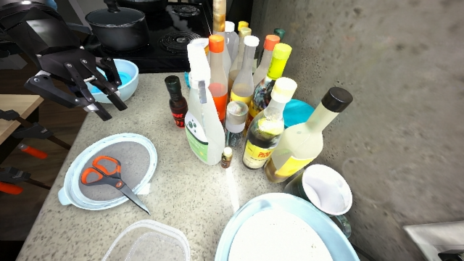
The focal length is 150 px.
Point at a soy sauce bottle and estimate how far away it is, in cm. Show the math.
Position in the image: (268, 129)
Edges: (247, 129), (279, 140)
Size in the image = √((279 − 247)² + (140 − 129)²) = 34 px
Real size ≈ 6.4 cm
Distance = focal length × real size ÷ size in the image = 150 × 6.4 ÷ 34 = 28.2 cm
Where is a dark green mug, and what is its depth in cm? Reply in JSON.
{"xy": [334, 203], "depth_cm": 30.3}
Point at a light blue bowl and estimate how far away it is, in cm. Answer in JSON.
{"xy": [318, 221], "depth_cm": 26.4}
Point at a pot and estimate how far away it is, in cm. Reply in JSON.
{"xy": [135, 35], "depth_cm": 55.7}
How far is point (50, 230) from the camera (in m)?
0.284
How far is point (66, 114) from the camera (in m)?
1.487
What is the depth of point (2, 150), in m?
0.464
